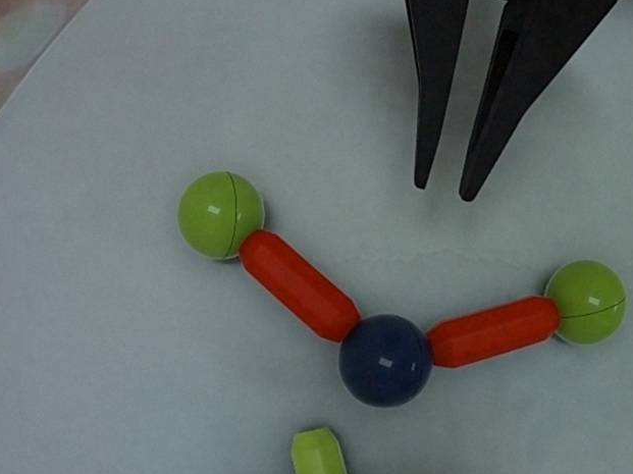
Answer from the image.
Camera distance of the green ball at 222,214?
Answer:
167 millimeters
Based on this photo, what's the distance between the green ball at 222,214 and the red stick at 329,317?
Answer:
53 millimeters
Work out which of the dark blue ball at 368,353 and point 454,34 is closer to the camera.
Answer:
Point 454,34
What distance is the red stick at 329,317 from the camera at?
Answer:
161 millimeters
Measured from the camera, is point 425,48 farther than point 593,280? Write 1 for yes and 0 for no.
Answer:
0
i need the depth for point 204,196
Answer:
167 millimeters
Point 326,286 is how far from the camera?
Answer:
166 millimeters
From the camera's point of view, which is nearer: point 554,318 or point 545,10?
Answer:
Point 545,10
